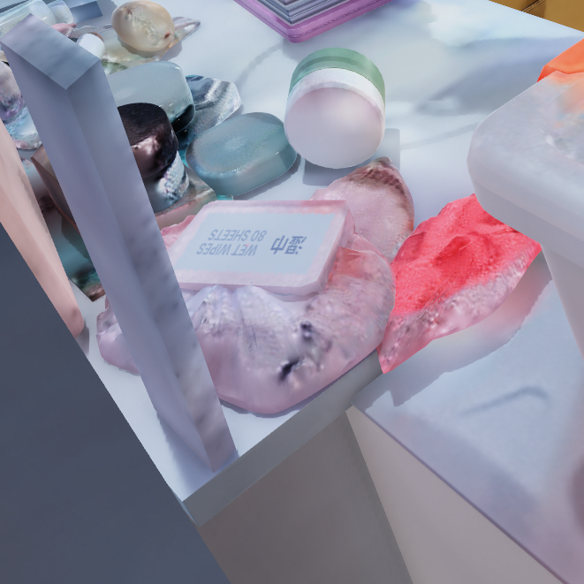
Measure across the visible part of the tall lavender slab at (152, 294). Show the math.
Physical span ≈ 21.5 cm
Edges: (35, 16), (223, 462)
Apparent span = sqrt((223 - 35)^2 + (462 - 16)^2) = 484 px
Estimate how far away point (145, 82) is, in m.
0.624
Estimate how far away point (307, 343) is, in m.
0.440
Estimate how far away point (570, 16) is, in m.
0.910
